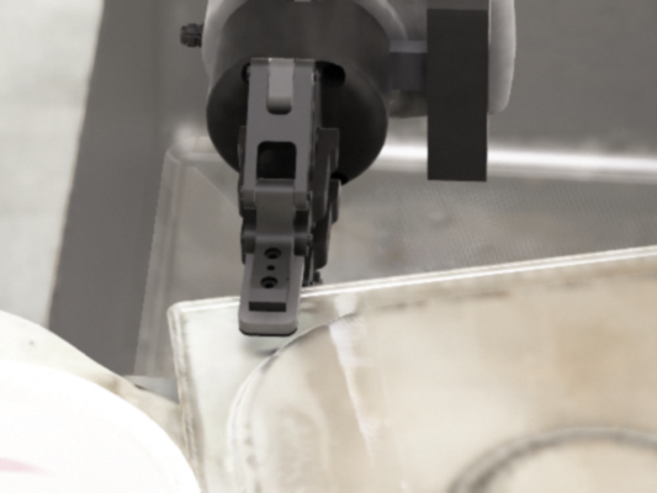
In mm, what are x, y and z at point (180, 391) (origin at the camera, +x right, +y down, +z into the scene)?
(-54, 53, 1013)

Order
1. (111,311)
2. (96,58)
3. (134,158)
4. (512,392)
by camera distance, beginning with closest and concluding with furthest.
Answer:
(512,392)
(96,58)
(111,311)
(134,158)

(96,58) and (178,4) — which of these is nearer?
(96,58)

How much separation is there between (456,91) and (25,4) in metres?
0.216

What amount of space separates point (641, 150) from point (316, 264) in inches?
20.69

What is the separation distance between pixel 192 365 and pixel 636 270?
175mm

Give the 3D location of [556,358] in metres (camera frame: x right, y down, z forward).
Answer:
(0.083, 0.041, 1.016)

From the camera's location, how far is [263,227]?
3.475 ft

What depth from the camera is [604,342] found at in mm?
1023

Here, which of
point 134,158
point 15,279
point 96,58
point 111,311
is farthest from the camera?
point 134,158

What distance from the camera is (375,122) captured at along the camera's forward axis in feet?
3.712

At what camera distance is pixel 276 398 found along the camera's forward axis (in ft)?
3.296

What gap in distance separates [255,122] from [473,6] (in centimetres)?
11.6

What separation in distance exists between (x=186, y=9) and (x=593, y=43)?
226 mm

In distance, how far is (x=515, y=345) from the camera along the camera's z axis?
3.358ft

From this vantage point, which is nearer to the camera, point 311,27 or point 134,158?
point 311,27

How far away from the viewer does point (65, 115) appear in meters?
1.180

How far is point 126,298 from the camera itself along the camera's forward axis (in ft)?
4.733

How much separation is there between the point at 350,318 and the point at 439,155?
0.149 meters

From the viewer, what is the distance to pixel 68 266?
3.742ft

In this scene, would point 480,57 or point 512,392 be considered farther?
point 480,57

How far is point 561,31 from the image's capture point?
1.543 meters

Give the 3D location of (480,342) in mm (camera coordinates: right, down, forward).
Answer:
(56, 35, 1026)
